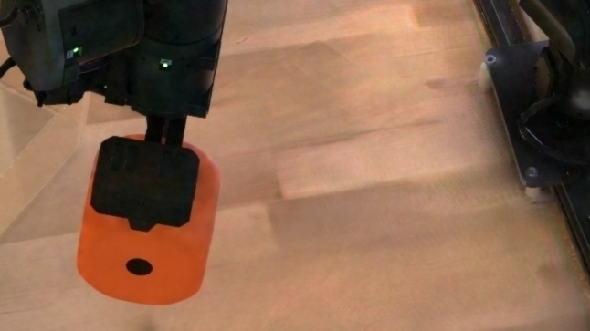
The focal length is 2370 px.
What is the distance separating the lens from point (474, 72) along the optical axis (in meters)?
1.782

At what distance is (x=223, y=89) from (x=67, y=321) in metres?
0.235

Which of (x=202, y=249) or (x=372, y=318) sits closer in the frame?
(x=202, y=249)

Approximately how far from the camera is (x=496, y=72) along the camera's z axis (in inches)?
68.86

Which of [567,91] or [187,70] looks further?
[567,91]

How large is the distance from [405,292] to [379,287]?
0.018 metres

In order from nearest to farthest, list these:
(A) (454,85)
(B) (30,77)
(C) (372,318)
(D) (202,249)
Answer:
(B) (30,77) → (D) (202,249) → (C) (372,318) → (A) (454,85)

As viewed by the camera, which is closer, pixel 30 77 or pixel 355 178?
pixel 30 77

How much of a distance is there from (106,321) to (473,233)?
270mm

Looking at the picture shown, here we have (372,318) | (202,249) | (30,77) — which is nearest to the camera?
(30,77)

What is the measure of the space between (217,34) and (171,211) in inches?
4.19

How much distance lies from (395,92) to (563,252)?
0.602ft

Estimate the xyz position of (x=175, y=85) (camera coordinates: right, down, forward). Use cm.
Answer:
(-7.0, -4.7, 138.6)

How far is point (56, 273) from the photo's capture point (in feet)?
5.412

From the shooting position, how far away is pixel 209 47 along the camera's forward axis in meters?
1.377

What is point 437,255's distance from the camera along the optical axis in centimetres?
167.5

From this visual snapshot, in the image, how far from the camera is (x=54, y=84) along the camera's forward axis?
1.311 meters

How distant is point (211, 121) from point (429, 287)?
0.211m

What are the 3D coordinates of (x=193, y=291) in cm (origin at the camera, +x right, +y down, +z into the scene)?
(-6.5, 8.0, 150.8)

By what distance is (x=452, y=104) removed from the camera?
1762 mm

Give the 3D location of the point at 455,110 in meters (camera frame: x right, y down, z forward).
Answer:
(0.119, -0.041, 1.758)

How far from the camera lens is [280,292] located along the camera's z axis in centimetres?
164.9

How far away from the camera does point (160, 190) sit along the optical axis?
1.361 m
